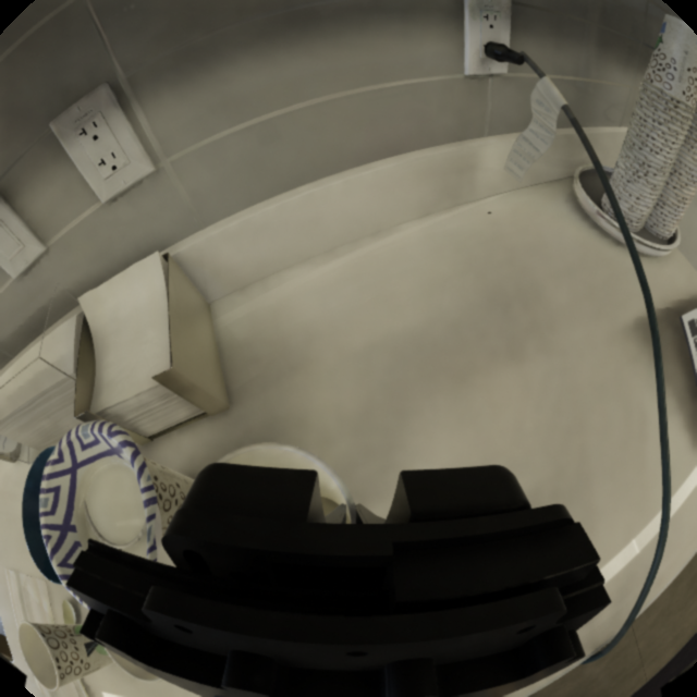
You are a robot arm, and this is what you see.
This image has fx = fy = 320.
<question>The napkin holder at (191, 335), left of the hand or right of it?
A: left B: right</question>
<answer>A</answer>
<question>I need the distance between the fingertips and the patterned paper bowl at (130, 494).
A: 110 millimetres B: 179 millimetres C: 291 millimetres</question>
<answer>B</answer>
<question>What distance along the pointing axis separates the jaws from the napkin holder at (191, 335)?
A: 115 millimetres B: 186 millimetres C: 71 millimetres</question>
<answer>B</answer>
